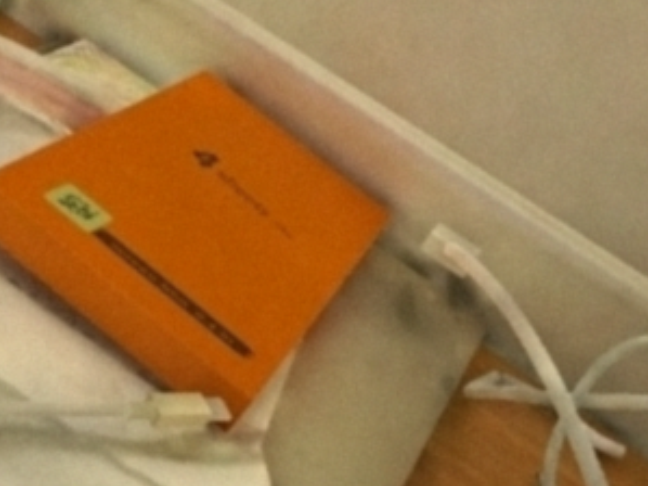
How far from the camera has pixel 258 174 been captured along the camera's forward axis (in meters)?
0.402

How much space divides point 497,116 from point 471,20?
3.8 cm

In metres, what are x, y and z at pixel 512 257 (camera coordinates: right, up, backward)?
(0.072, -0.005, -0.441)

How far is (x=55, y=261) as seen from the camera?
29.9 centimetres

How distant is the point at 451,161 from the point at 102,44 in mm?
158

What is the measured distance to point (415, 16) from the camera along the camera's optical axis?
438mm

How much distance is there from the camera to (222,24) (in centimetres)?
45.1

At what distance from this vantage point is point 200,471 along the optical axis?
0.933 feet

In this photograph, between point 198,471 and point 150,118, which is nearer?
point 198,471

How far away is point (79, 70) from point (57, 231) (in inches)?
6.38

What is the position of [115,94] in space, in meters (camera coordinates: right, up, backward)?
(-0.084, 0.060, -0.444)

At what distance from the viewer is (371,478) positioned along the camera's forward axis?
0.333 metres

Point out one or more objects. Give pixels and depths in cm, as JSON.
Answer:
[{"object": "orange box", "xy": [193, 244], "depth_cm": 33.8}]

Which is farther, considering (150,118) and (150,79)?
(150,79)

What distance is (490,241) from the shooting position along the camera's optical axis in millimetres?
442

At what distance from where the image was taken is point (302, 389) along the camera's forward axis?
0.349 metres

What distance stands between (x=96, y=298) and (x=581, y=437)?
0.132 m
